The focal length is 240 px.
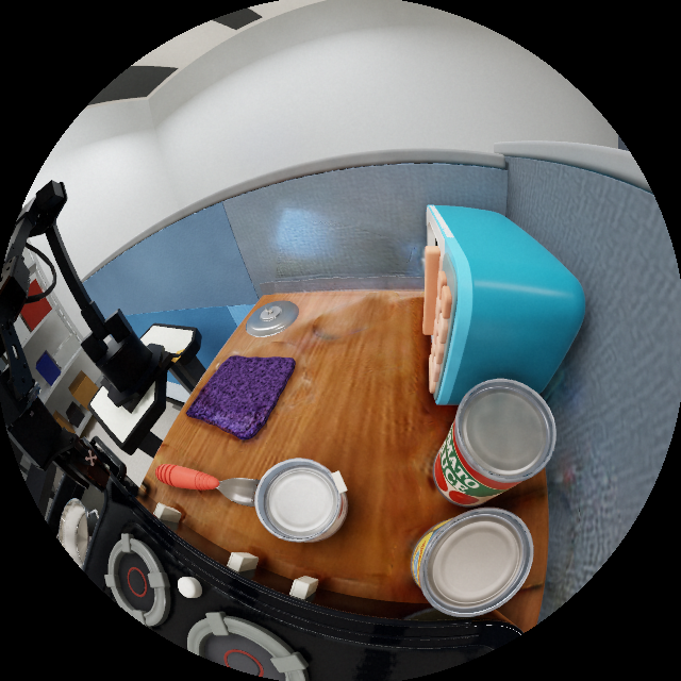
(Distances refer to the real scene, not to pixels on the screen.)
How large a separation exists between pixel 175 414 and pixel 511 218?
1.69 meters

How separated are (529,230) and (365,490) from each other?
310 millimetres

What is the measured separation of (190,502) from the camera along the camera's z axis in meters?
0.17

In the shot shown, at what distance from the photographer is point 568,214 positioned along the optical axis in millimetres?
110

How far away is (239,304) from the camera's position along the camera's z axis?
484 mm

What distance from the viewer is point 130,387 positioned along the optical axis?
29.6 cm

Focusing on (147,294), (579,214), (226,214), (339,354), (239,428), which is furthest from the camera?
(147,294)

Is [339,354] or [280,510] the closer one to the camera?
[280,510]

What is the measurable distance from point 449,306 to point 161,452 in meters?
0.34

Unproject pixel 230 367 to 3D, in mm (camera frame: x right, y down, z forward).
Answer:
(-147, 36, 295)

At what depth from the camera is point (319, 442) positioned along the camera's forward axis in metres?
0.21

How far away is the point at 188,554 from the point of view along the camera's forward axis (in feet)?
0.31

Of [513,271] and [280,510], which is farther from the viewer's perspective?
[280,510]

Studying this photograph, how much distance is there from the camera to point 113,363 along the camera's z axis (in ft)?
0.87

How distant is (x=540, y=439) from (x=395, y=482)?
0.12 m

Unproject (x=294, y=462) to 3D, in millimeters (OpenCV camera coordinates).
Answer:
(-36, 94, 165)

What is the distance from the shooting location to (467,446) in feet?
0.35
